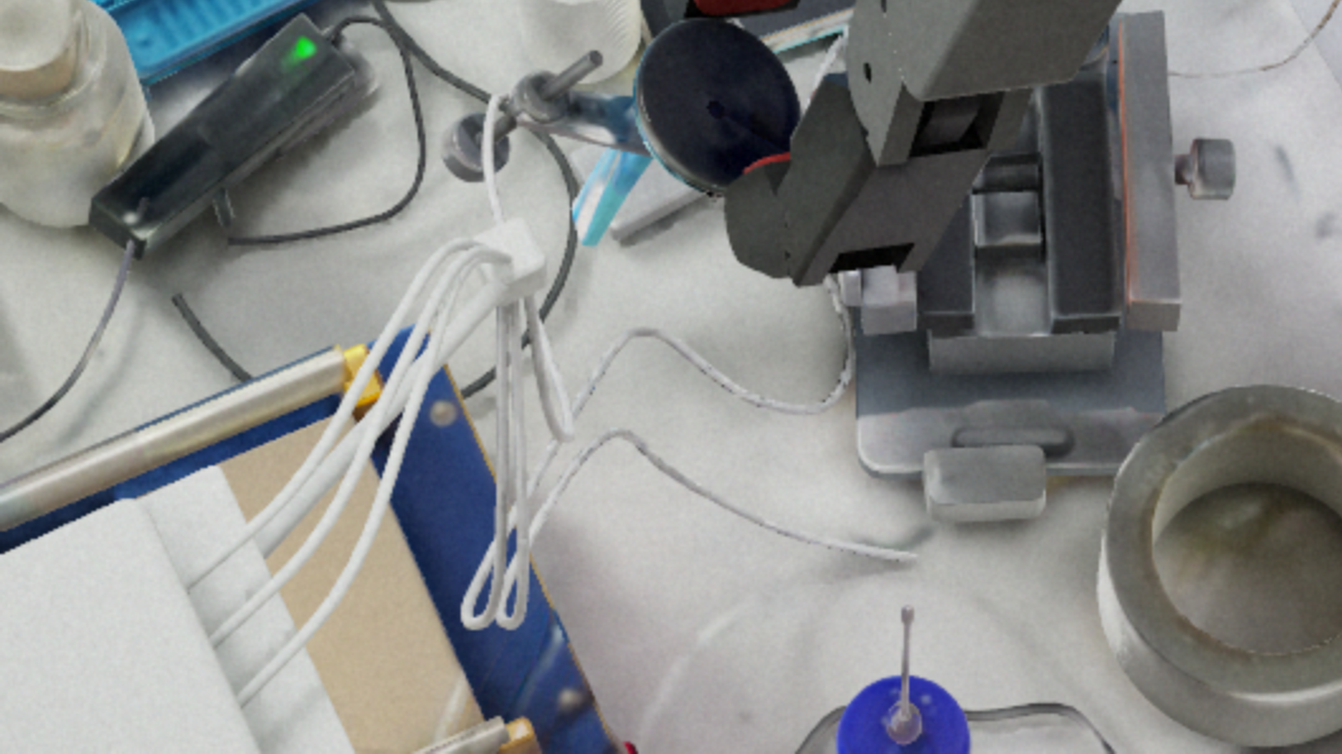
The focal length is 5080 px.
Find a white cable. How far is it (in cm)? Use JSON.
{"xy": [500, 555], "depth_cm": 139.0}
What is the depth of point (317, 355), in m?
1.56
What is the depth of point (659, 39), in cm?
155.6
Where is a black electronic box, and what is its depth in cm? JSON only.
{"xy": [269, 102], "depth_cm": 170.0}
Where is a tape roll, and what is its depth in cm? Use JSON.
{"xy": [1173, 449], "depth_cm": 161.3}
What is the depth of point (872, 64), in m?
1.40
